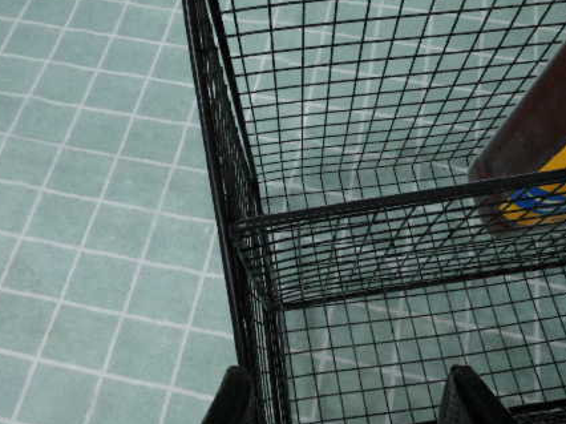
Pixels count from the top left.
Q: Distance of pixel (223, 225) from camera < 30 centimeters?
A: Yes.
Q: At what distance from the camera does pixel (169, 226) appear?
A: Roughly 34.6 centimeters.
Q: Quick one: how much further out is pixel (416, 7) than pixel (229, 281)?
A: Roughly 27.0 centimeters.
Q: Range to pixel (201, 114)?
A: Roughly 13.2 centimeters.
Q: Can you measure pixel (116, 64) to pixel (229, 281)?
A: Roughly 33.1 centimeters.
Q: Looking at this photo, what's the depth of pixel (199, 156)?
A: Roughly 36.6 centimeters.
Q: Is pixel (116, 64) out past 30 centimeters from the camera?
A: Yes.
